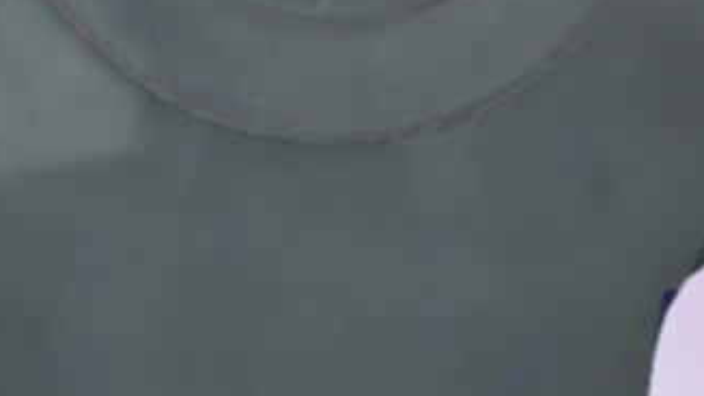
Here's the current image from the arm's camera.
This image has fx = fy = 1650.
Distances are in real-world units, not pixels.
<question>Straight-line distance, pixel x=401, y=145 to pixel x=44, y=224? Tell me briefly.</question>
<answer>It's about 0.033 m.</answer>
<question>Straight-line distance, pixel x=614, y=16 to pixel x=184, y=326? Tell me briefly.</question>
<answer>It's about 0.048 m.</answer>
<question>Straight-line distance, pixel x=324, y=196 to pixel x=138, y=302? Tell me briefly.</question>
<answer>It's about 0.019 m.</answer>
